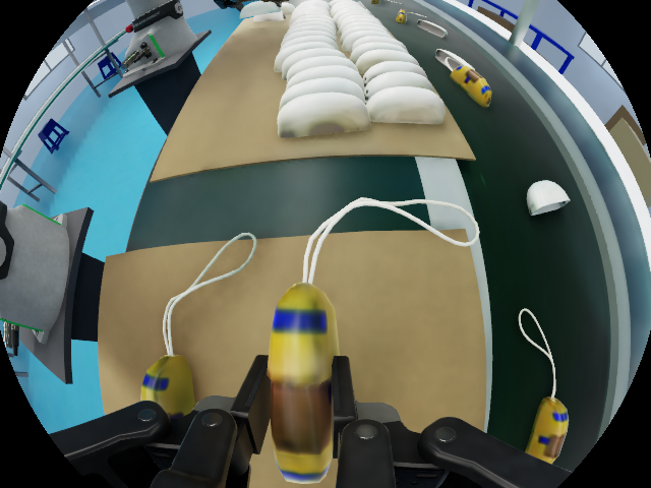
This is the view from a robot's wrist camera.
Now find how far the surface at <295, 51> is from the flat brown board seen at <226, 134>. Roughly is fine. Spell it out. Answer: sixteen centimetres
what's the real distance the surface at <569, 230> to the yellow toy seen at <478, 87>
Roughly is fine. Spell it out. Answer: twenty-six centimetres
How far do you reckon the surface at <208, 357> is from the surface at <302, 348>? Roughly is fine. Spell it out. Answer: twelve centimetres
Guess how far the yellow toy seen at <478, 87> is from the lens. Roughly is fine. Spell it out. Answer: twenty-six centimetres
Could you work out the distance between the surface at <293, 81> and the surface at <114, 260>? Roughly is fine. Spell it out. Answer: twenty-seven centimetres
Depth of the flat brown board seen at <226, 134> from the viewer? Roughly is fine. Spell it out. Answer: twenty-two centimetres
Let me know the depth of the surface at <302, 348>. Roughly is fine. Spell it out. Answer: seven centimetres
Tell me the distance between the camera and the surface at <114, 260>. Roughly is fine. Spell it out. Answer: seventeen centimetres
